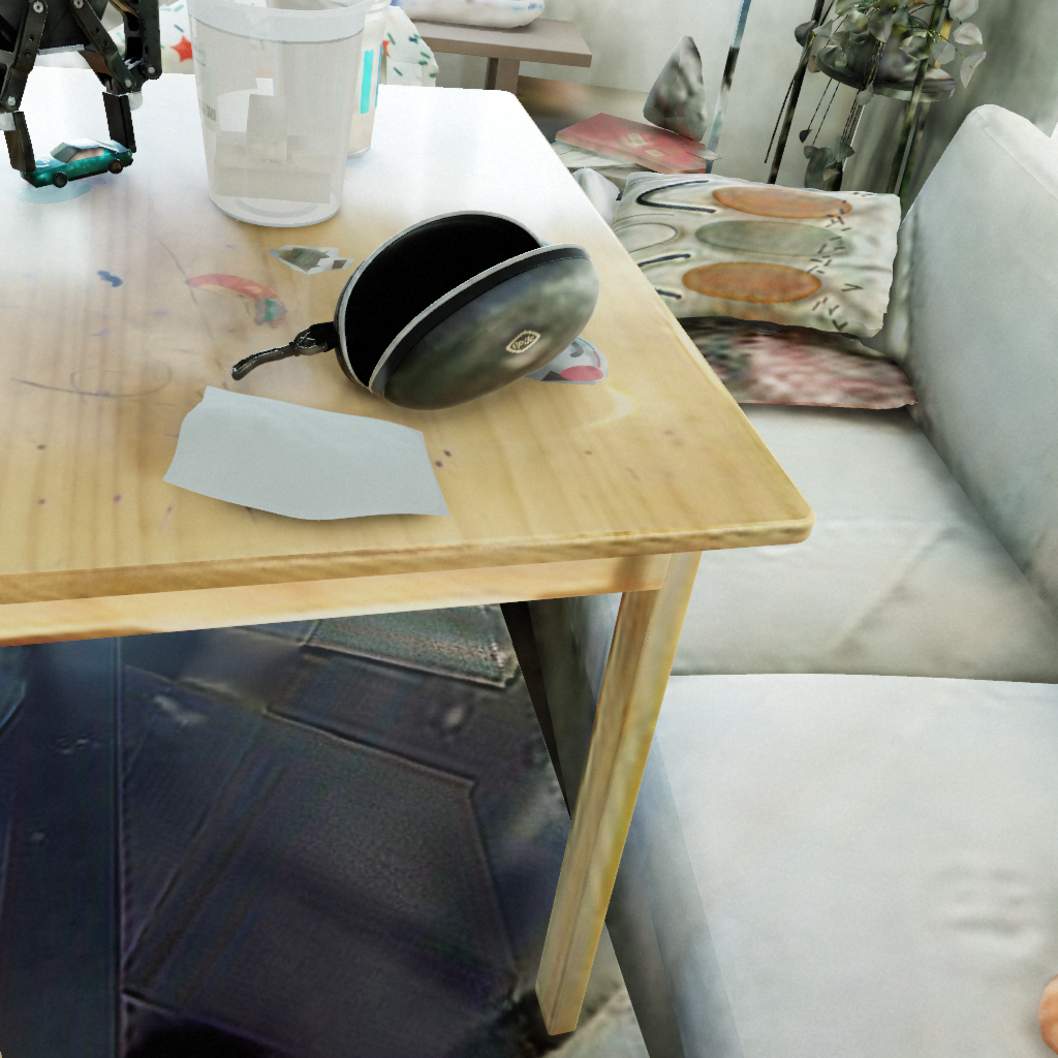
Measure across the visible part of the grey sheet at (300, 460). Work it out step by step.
Real size ≈ 12.0 cm
Opposite edges: (178, 437), (440, 488)
Size in pixels = √((440 - 178)² + (488 - 437)²) = 267 px
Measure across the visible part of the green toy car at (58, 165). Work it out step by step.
Real size ≈ 7.0 cm
Opposite edges: (20, 175), (125, 148)
Size in pixels = √((125 - 20)² + (175 - 148)²) = 108 px
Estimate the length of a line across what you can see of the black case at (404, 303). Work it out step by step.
Real size ≈ 9.3 cm
Opposite edges: (377, 248), (454, 406)
Size in pixels = √((454 - 377)² + (406 - 248)²) = 176 px
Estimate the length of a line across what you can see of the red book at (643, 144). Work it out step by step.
Real size ≈ 24.6 cm
Opposite edges: (576, 123), (705, 164)
Size in pixels = √((705 - 576)² + (164 - 123)²) = 135 px
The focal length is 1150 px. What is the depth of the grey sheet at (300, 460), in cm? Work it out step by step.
Depth = focal length · real size / size in pixels = 1150 · 12.0 / 267 = 51.7 cm
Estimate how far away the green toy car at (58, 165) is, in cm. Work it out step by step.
Depth = focal length · real size / size in pixels = 1150 · 7.0 / 108 = 74.5 cm
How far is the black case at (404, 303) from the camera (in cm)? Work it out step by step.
Depth = focal length · real size / size in pixels = 1150 · 9.3 / 176 = 60.8 cm
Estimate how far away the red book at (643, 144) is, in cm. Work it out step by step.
Depth = focal length · real size / size in pixels = 1150 · 24.6 / 135 = 209.6 cm
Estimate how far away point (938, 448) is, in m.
1.626
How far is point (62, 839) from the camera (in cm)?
98.3
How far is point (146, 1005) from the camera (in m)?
0.882
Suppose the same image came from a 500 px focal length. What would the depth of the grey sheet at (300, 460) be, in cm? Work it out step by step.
Depth = focal length · real size / size in pixels = 500 · 12.0 / 267 = 22.5 cm
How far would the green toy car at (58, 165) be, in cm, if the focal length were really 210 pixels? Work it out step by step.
Depth = focal length · real size / size in pixels = 210 · 7.0 / 108 = 13.6 cm
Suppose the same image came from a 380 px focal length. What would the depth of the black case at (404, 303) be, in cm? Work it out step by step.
Depth = focal length · real size / size in pixels = 380 · 9.3 / 176 = 20.1 cm
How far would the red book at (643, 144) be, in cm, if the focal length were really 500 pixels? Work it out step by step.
Depth = focal length · real size / size in pixels = 500 · 24.6 / 135 = 91.1 cm
